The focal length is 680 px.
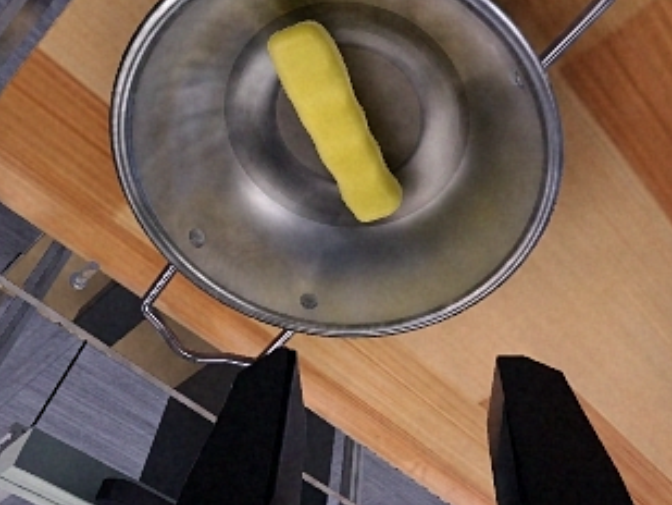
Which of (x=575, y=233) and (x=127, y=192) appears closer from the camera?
(x=127, y=192)

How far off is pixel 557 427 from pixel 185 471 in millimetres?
780

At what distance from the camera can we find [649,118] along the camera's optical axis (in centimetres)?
16.9

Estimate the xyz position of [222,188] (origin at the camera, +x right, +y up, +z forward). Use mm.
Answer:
(-29, 17, 182)

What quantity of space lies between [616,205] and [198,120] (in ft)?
0.377

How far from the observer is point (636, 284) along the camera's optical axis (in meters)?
0.201

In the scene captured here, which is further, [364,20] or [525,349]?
[525,349]

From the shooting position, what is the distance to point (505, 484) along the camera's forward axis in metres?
0.111

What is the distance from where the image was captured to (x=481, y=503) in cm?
27.9

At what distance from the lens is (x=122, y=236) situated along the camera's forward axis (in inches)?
8.21

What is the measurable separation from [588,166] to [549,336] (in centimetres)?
6.4

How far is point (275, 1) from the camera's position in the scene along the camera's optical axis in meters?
0.153

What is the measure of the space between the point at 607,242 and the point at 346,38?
9.6 cm

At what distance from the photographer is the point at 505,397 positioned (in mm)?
114

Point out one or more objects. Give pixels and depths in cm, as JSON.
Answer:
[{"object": "yellow stick", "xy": [305, 79], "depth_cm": 15.7}, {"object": "silver metal bowl", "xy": [272, 240], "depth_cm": 18.9}]

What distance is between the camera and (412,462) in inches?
10.44

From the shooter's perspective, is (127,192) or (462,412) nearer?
(127,192)

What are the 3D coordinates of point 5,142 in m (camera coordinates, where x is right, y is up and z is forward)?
(-0.088, 0.029, 0.193)
